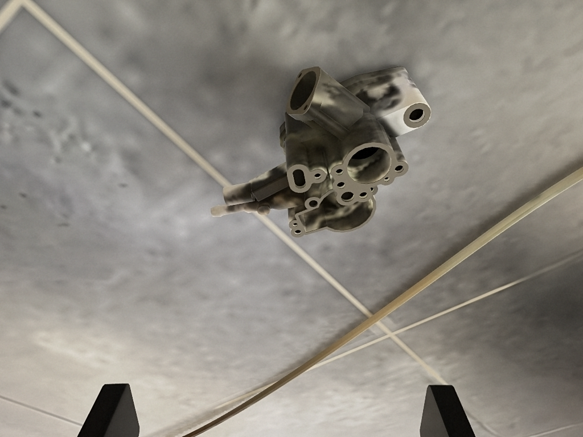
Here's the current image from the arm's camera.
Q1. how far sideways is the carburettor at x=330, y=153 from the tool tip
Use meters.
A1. 0.025 to the right

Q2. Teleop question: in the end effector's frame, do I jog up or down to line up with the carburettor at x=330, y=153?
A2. up

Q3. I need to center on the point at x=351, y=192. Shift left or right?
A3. right

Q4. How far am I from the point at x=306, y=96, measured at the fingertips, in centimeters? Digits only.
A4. 16.5

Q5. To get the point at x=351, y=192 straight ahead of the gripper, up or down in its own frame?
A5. up

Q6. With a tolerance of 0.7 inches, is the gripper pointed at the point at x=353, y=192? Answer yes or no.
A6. no

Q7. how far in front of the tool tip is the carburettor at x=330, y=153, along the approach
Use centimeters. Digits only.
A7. 12.3

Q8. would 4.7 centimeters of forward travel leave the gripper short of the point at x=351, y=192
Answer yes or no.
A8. yes

